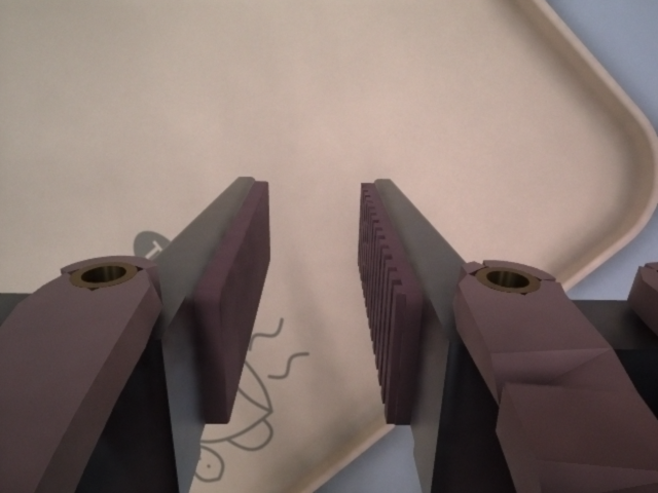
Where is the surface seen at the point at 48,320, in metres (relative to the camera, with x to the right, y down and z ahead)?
(-0.022, 0.006, 0.038)

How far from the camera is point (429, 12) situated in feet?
0.639

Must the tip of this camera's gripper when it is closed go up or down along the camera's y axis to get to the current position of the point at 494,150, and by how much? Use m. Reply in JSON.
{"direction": "up", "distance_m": 0.033}

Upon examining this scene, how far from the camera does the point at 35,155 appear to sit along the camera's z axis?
212 millimetres

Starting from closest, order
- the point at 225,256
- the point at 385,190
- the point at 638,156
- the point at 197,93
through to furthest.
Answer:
1. the point at 225,256
2. the point at 385,190
3. the point at 638,156
4. the point at 197,93

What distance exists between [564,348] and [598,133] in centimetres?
18.5

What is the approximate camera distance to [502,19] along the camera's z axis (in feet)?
0.631

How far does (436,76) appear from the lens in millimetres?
195

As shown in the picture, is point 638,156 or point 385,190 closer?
point 385,190

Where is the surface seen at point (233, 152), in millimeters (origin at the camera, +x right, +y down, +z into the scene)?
(-40, -39, 204)

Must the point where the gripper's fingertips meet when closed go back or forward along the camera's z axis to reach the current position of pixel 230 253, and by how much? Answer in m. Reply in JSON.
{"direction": "back", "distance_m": 0.043}

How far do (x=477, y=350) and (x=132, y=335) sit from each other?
0.028 meters

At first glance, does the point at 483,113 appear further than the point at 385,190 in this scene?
Yes

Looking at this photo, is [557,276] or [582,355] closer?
[582,355]

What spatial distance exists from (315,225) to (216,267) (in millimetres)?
139

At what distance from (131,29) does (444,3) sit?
130 millimetres

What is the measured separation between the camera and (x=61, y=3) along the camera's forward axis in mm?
208

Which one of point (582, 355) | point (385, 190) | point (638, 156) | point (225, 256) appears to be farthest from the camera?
point (638, 156)

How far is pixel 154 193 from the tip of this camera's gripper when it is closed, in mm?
121

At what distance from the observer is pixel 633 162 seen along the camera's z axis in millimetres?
187

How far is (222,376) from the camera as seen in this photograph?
61 millimetres

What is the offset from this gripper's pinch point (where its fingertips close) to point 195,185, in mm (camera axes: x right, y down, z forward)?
(-53, -21, 95)

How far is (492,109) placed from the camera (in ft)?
0.636

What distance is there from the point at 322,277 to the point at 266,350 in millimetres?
39

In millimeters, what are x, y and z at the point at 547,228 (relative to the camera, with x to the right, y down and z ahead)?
(87, -7, 194)

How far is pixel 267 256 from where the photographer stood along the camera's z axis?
10.9 cm

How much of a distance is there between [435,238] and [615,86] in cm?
14.8
